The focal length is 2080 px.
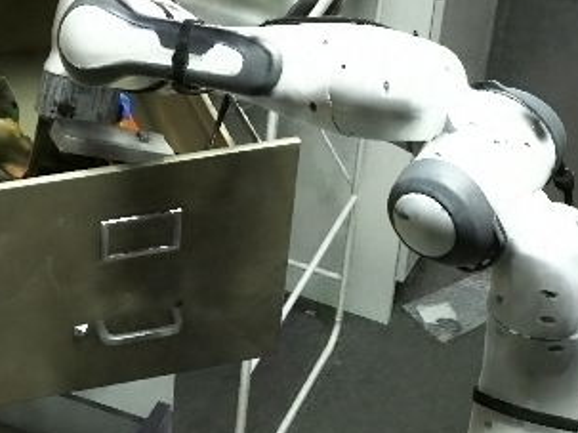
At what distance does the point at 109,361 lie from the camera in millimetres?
2309

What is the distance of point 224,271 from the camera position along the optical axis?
2.288 meters

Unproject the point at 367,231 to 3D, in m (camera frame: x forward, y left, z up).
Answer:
(3.920, -0.147, -0.029)

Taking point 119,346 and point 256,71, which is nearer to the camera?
point 256,71

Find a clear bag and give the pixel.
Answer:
(449,313)

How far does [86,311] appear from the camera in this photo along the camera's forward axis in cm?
225.2

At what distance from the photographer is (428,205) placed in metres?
1.941

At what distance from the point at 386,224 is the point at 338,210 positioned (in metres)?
0.096

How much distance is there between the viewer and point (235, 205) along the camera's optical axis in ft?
7.331

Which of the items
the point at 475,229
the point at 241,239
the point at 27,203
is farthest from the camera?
the point at 241,239

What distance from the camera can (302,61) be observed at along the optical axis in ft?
6.639

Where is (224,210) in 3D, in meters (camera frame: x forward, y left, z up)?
(2.234, 0.070, 0.006)

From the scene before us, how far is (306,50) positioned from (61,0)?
0.336 m

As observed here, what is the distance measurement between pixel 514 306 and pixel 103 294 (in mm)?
476

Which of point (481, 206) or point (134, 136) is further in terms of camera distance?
point (134, 136)

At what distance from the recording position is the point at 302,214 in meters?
3.960

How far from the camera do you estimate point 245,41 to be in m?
2.027

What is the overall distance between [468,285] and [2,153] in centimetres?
185.8
